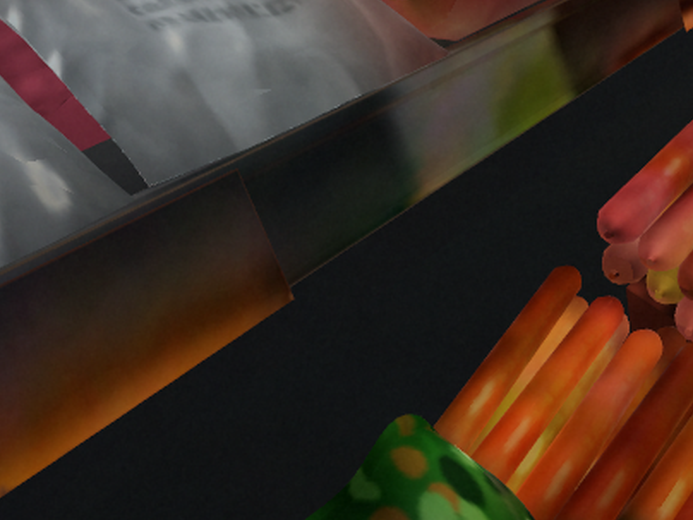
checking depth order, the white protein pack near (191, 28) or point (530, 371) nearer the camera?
the white protein pack near (191, 28)

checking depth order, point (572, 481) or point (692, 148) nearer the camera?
point (572, 481)

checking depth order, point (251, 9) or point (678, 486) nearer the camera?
point (251, 9)

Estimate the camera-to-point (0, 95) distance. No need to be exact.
about 18 cm

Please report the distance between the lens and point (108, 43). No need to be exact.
about 19 cm

